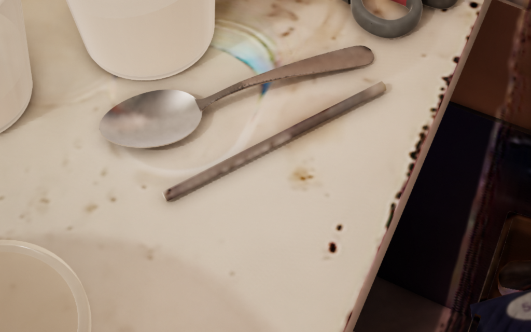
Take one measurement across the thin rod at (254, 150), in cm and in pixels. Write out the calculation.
Physical span: about 14.8 cm
Edges: (163, 197), (385, 85)
Span in pixels = sqrt((385 - 163)^2 + (197 - 85)^2) = 249 px
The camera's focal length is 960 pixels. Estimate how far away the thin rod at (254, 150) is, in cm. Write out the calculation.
Distance = focal length * physical span / span in pixels = 960 * 14.8 / 249 = 57.1 cm
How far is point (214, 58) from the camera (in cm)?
59.6
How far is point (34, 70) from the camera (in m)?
0.596
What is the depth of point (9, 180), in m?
0.547
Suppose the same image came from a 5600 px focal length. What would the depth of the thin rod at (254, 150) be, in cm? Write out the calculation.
Distance = focal length * physical span / span in pixels = 5600 * 14.8 / 249 = 332.9 cm
